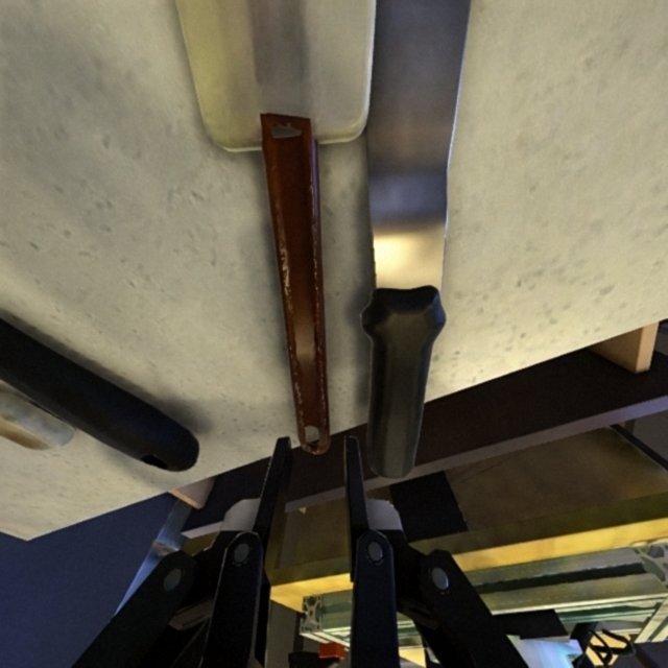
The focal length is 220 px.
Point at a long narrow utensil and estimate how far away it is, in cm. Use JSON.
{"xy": [43, 435], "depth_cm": 13.0}
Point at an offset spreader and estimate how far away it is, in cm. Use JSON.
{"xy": [422, 128], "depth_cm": 7.0}
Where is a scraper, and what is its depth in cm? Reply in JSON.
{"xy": [249, 71], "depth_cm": 5.9}
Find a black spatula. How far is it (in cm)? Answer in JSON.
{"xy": [42, 377], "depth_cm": 10.2}
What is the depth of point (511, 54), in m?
0.06
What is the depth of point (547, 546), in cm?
26.1
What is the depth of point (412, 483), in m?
0.38
